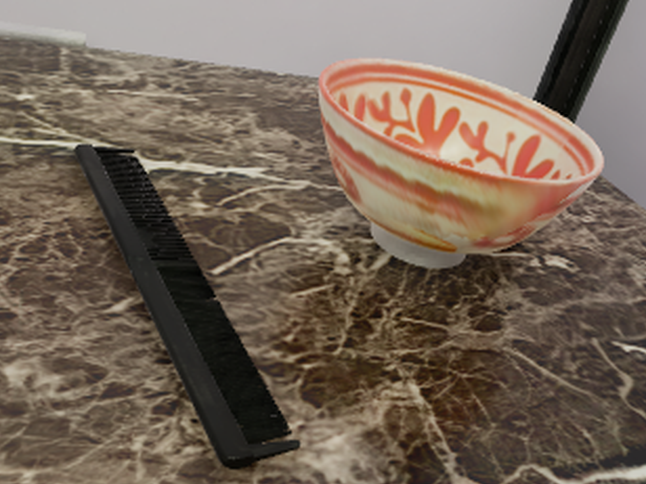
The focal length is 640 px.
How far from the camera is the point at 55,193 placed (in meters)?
0.248

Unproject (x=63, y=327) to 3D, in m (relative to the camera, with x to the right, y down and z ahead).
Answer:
(-0.074, 0.025, 0.190)

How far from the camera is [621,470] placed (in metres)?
0.185

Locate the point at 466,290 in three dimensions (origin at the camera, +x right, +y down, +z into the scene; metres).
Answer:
(0.058, 0.019, 0.251)

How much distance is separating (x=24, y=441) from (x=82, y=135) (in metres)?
0.170

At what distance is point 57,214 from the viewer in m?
0.237

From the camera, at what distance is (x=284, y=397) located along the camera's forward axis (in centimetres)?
18.4

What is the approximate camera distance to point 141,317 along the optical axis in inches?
7.88

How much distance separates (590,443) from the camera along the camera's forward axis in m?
0.192

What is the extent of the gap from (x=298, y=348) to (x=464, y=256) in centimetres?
9.7

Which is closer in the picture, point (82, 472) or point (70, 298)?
point (82, 472)

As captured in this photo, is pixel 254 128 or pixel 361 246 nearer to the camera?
pixel 361 246

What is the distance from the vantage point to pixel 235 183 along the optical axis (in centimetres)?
28.5

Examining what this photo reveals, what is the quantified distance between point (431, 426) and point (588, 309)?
0.110 metres

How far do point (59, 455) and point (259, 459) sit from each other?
0.152 ft

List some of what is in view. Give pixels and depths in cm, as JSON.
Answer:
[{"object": "black comb", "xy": [212, 382], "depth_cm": 17.7}]

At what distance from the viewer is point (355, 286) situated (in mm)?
238
